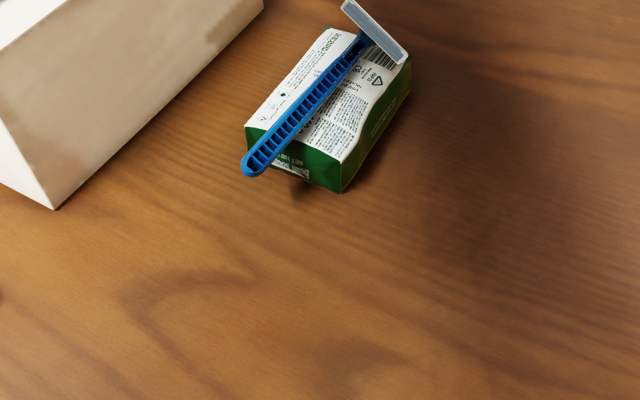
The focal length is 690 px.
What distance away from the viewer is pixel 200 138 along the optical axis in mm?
380

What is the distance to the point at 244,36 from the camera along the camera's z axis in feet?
1.422

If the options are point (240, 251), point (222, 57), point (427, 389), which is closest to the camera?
point (427, 389)

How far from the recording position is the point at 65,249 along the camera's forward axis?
0.338m

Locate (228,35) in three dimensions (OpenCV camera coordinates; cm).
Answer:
(-5.6, -10.0, 42.4)

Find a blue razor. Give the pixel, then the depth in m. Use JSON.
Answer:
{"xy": [328, 76], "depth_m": 0.349}

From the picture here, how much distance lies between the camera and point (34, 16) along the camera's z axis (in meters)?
0.302

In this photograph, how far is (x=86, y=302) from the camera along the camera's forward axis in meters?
0.318

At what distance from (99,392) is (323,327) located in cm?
9.8

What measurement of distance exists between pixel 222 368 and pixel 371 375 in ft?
0.208

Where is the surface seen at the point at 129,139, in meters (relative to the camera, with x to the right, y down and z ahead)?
(-0.104, -0.033, 0.380)

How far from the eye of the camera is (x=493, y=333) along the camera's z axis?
0.976 feet

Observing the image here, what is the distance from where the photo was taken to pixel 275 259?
328mm

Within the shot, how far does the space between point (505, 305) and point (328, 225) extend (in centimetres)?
9.1

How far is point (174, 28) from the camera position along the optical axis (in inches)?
14.88

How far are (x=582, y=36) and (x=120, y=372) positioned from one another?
320 mm

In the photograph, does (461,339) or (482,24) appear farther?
(482,24)
